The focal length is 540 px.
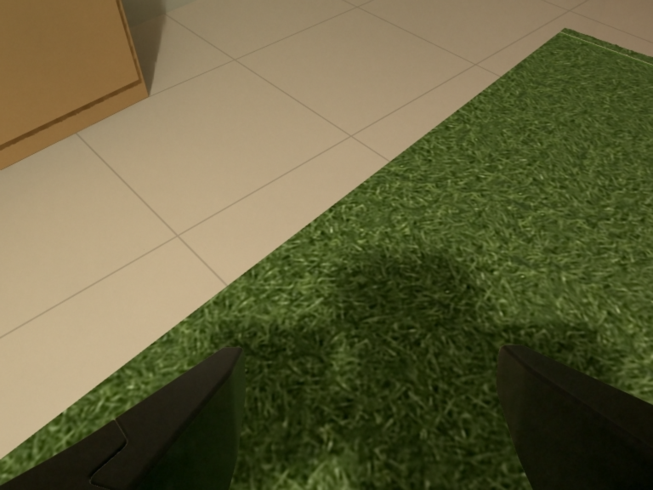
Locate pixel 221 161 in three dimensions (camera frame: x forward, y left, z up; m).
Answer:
(1.470, 0.288, 0.229)

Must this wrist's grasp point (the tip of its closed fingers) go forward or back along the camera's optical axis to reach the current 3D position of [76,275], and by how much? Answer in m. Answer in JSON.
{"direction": "forward", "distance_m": 1.102}

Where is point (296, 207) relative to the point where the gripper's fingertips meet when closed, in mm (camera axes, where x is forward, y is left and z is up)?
(1243, 85, 119)

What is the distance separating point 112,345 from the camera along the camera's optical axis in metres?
1.09

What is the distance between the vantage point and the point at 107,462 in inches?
2.45

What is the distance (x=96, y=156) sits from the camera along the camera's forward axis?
58.32 inches

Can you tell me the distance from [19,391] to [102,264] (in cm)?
32.0

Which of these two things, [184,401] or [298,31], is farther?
[298,31]

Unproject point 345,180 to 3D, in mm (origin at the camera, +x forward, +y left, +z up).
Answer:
(1419, -51, 170)

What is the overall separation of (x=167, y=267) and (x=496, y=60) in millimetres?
1296

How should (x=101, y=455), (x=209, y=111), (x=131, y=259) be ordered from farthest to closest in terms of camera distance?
(x=209, y=111) → (x=131, y=259) → (x=101, y=455)

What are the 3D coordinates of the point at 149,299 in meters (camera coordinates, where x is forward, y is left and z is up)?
(1.168, 0.386, -0.118)

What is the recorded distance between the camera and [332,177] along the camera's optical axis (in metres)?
1.43

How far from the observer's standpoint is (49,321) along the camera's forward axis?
1.13 meters

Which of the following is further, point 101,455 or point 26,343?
point 26,343

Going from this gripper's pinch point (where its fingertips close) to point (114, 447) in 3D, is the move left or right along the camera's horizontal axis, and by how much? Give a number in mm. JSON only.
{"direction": "left", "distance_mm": 35}

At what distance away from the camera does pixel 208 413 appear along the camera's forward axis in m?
0.08

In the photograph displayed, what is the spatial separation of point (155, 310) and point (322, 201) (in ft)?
1.60

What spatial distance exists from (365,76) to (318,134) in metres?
0.34

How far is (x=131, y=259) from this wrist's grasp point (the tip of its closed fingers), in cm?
122.3

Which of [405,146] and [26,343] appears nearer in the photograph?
[26,343]

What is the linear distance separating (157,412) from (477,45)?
6.622 ft

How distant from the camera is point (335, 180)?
1.42 m

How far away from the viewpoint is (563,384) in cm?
8.5

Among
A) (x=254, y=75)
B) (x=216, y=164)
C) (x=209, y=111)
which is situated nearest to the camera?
(x=216, y=164)

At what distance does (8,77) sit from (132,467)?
60.07 inches

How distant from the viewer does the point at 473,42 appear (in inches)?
74.55
